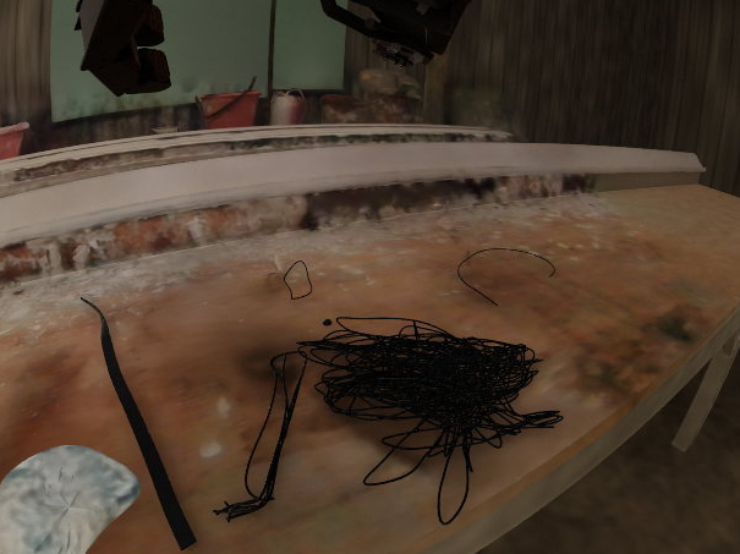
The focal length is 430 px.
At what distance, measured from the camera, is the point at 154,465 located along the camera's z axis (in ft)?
0.699

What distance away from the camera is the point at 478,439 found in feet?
0.769

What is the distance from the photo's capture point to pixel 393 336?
33.5cm

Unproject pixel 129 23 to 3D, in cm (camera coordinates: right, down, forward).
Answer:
(-8.6, -8.4, 11.5)

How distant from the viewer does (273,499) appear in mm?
201

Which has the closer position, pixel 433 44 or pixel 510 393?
pixel 433 44

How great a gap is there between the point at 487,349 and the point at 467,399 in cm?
6.3

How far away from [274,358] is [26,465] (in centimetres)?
19.4

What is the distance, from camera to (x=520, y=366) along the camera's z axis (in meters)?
0.299

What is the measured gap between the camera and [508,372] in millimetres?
293

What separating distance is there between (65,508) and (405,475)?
179mm

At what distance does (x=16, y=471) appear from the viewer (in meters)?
0.179

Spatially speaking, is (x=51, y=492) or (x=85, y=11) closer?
(x=85, y=11)

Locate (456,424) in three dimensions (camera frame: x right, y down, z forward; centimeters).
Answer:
(5.0, 8.9, 24.5)

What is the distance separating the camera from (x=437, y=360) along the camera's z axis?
30.8cm

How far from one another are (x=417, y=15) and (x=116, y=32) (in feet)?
0.344
